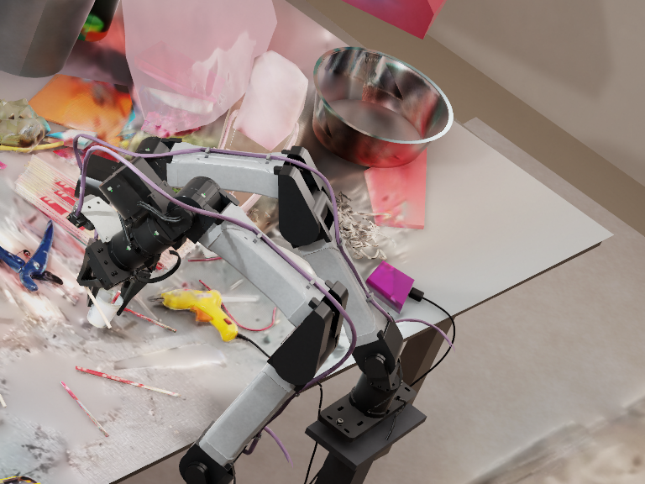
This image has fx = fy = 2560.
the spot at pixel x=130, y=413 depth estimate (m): 3.93
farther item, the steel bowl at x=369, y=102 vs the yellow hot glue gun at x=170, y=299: steel bowl
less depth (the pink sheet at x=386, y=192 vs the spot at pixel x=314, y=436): spot at pixel x=314, y=436
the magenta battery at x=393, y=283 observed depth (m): 4.42
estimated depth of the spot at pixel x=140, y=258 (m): 3.54
